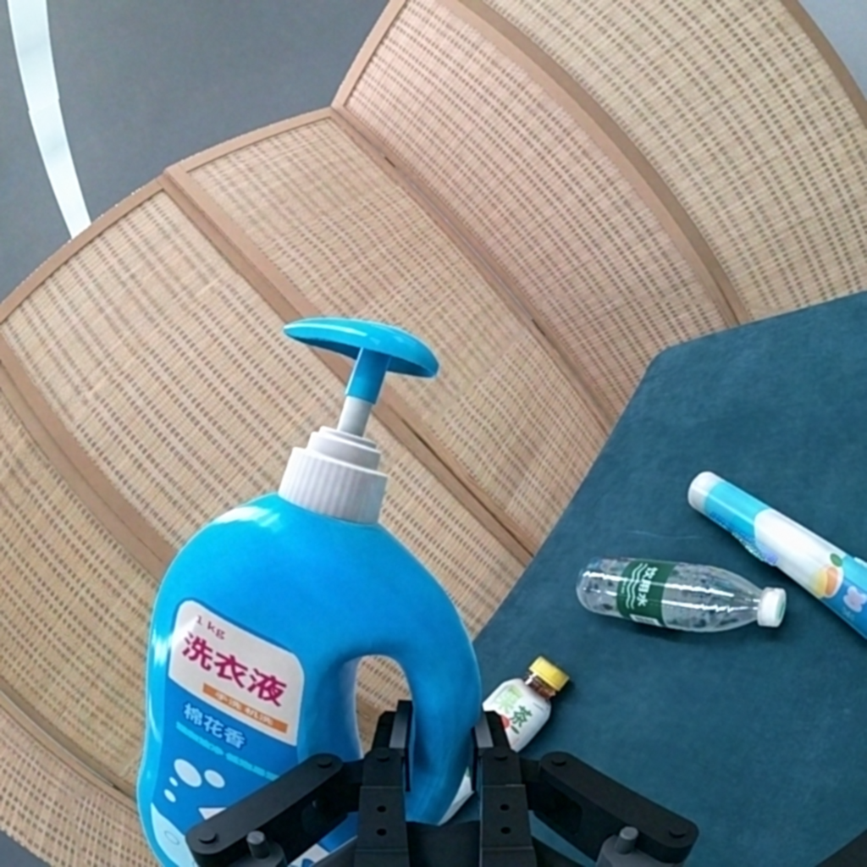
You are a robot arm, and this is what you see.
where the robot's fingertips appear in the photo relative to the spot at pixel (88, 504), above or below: Below
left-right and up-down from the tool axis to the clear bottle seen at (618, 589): Right 180 mm; down 19 mm
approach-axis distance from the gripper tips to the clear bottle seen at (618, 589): 235 mm
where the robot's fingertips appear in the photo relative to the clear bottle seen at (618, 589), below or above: Below
